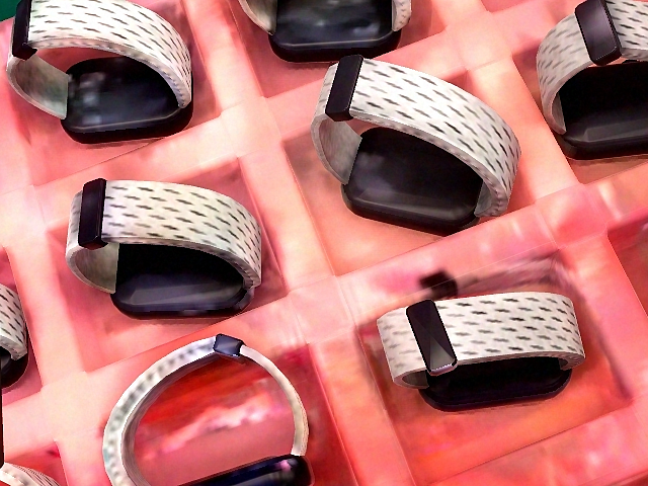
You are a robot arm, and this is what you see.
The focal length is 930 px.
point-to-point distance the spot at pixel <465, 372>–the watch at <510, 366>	0.6 inches.
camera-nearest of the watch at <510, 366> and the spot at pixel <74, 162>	The watch at <510, 366>.
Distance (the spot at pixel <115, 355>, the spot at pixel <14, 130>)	3.7 inches.
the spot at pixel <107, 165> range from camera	13.4 inches.
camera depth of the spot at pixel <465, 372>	12.4 inches.
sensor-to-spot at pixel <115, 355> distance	13.4 inches.
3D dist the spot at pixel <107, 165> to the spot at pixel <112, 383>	3.2 inches.
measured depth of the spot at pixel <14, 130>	13.8 inches.
